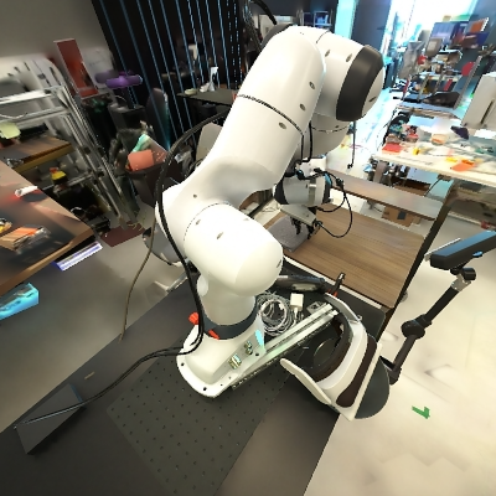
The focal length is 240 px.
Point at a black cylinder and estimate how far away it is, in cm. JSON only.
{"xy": [316, 285], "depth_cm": 74.9}
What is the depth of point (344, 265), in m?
0.965
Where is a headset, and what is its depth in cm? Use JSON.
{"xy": [358, 365], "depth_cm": 52.6}
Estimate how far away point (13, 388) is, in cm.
134.2
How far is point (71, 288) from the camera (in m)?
1.828
